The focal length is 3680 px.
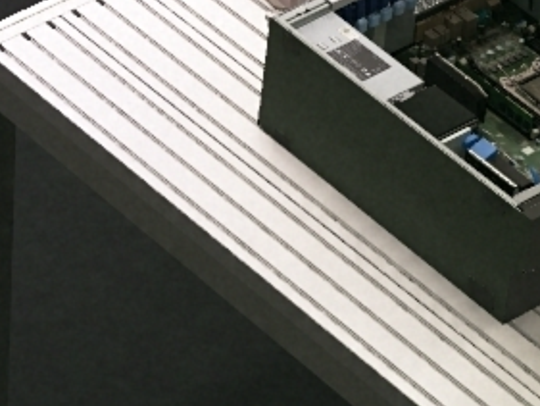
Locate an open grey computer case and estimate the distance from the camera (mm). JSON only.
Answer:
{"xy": [442, 191], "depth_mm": 4232}

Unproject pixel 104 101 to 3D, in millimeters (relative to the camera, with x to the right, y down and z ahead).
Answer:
(-203, -125, 4514)

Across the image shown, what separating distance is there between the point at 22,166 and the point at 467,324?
150.0 centimetres

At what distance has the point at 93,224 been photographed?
5515mm

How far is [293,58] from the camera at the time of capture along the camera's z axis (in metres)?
4.368

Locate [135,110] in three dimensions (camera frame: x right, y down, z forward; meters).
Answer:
(-0.165, -0.113, 4.495)

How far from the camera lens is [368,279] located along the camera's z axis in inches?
169.14

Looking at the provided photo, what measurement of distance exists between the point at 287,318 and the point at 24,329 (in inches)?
44.11

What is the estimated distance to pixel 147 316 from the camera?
211.33 inches

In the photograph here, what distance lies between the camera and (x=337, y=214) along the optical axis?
437.2cm

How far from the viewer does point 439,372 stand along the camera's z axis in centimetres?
418.3

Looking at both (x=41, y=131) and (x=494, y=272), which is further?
(x=41, y=131)

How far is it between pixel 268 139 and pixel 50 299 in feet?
3.249

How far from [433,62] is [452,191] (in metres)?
0.286

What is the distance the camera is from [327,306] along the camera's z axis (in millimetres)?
4247

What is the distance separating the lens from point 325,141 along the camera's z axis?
172.52 inches
